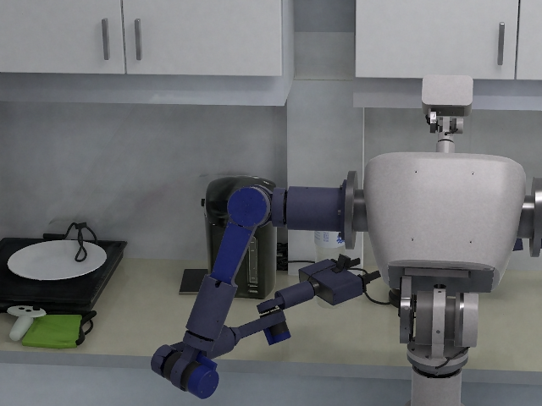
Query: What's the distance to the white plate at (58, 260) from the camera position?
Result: 3.51 m.
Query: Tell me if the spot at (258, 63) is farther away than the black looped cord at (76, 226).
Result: No.
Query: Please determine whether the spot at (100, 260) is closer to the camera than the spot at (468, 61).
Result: No.
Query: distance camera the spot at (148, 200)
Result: 3.57 m.
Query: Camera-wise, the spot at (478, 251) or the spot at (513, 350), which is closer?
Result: The spot at (478, 251).
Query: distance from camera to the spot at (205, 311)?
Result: 2.55 m.
